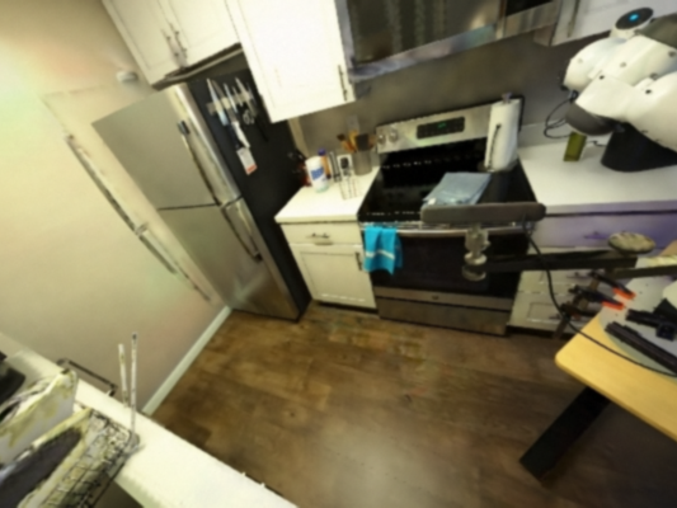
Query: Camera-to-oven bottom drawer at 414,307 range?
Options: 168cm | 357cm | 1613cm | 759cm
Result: 168cm
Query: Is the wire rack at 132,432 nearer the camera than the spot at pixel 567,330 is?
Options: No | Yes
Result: Yes
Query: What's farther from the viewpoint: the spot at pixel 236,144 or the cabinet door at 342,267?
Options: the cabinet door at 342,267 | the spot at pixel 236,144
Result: the cabinet door at 342,267
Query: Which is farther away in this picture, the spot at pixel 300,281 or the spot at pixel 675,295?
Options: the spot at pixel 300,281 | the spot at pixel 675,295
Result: the spot at pixel 300,281
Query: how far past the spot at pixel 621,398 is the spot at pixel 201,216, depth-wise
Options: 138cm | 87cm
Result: 87cm
